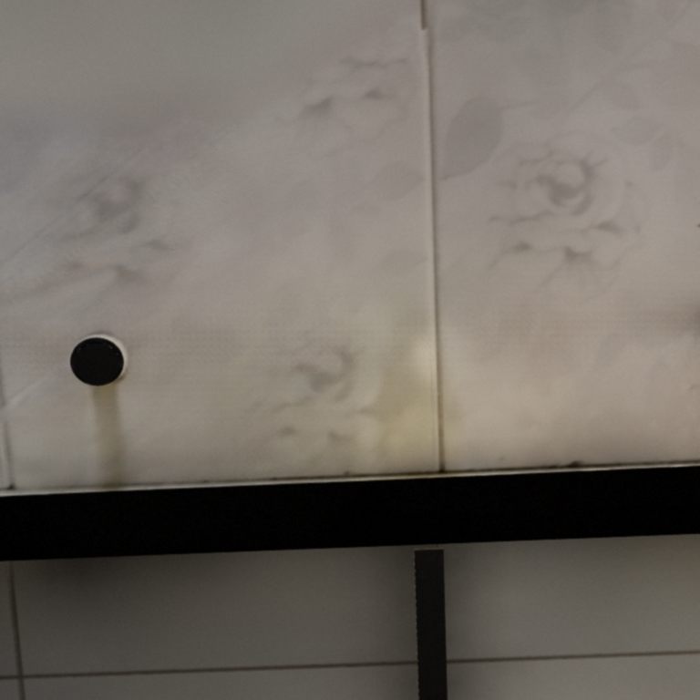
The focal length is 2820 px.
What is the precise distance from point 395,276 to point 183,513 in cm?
24.5

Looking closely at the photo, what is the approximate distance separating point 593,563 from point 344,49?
44.8 centimetres

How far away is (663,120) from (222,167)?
12.24 inches

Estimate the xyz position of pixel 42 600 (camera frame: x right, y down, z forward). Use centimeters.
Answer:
(-23.2, 18.9, 213.3)

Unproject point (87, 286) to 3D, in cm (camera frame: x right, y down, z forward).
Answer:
(-18.9, -4.5, 202.7)

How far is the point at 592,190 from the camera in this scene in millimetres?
2000

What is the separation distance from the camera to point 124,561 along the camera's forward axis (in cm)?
212.0

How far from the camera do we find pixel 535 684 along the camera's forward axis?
216.8 cm

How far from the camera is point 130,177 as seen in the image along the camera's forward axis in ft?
6.536

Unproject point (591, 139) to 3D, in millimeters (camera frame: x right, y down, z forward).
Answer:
(169, -148, 1984)

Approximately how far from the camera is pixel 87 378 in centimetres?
205.2

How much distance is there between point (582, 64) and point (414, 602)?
442 millimetres

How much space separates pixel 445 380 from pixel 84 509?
0.937ft

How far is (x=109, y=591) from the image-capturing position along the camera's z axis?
2131 millimetres

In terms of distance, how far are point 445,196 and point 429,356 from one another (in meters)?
0.125

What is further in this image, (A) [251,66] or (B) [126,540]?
(B) [126,540]

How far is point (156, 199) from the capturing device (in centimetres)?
199.9

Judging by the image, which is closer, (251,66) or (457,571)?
(251,66)

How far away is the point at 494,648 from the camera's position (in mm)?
2154

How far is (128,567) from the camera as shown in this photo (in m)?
2.122
